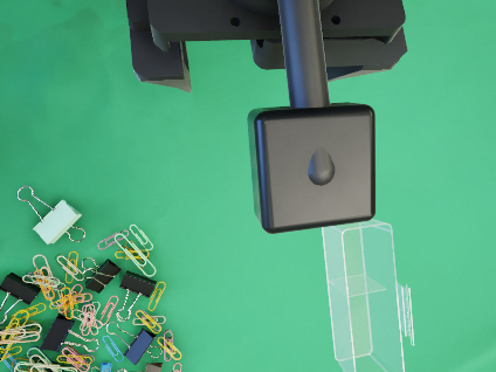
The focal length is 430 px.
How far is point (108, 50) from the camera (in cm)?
36.0
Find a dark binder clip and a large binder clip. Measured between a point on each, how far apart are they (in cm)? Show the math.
Dark binder clip: pixel (143, 336), depth ≈ 37.2 cm
Large binder clip: pixel (64, 215), depth ≈ 34.7 cm
Difference in the image plane ≈ 12.0 cm
Depth difference = 37.2 − 34.7 = 2.5 cm
Straight-line distance = √(difference in the image plane² + depth difference²) = √(12.0² + 2.5²) = 12.3 cm
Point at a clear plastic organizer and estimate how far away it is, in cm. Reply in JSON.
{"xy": [360, 297], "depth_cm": 42.8}
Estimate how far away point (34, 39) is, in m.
0.347
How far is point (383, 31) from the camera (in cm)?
17.6
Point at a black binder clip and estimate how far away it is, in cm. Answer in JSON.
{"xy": [18, 291], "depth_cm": 34.8}
